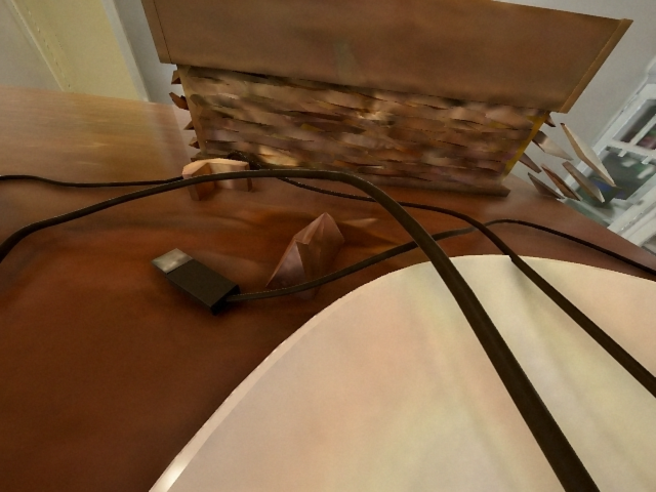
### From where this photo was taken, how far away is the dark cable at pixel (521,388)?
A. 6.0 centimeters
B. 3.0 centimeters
B.

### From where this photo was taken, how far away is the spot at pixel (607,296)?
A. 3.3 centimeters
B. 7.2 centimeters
B.

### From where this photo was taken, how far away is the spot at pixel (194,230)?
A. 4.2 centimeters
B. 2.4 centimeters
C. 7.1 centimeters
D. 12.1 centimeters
D.

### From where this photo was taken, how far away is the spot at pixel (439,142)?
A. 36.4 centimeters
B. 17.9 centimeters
B.

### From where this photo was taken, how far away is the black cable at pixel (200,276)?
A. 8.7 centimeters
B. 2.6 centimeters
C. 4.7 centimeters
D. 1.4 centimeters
A.

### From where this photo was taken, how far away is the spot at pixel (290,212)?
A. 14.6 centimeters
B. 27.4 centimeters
A.

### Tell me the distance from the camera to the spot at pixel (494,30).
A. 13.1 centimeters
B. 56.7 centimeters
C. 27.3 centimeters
A.

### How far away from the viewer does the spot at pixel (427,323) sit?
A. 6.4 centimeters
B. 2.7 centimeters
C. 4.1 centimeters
A.

